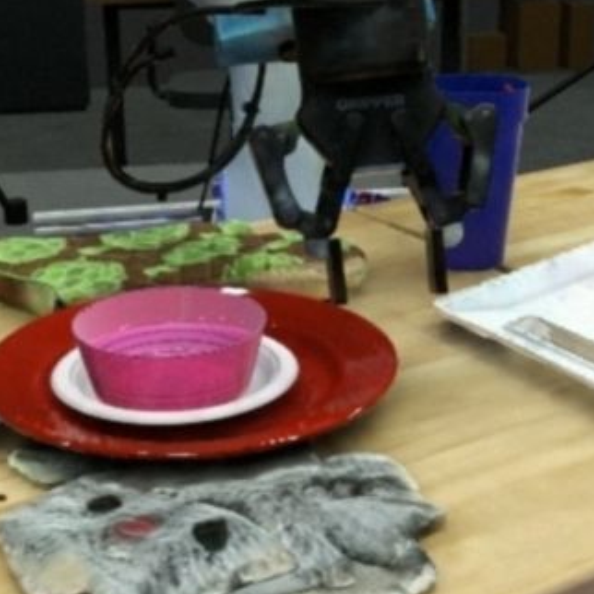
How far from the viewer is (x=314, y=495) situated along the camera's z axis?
0.638 metres

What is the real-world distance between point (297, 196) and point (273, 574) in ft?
2.691

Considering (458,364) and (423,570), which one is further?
(458,364)

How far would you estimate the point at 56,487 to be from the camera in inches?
25.78

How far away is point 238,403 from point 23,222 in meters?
1.001

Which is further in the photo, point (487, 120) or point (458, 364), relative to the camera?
point (458, 364)

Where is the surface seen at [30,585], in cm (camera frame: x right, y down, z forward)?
(-12.3, 13.3, 56.5)

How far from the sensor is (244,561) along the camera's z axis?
577 mm

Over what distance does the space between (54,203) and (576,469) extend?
119.7cm

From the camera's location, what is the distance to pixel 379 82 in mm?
665

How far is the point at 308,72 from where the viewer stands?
2.156 feet

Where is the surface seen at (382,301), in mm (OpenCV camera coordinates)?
(65, 3, 930)

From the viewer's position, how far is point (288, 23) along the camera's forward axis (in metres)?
0.716

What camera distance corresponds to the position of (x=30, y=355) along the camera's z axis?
0.787m

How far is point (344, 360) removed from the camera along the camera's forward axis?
781 millimetres

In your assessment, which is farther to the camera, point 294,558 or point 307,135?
point 307,135

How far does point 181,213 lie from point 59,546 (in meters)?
1.011
